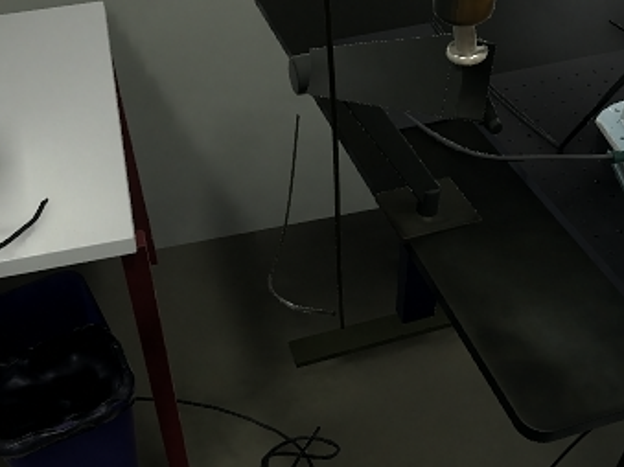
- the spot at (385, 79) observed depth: 0.4 metres
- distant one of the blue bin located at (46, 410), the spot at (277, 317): The spot at (277, 317)
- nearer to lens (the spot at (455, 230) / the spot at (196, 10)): The spot at (455, 230)
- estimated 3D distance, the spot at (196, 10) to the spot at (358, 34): 0.7 metres
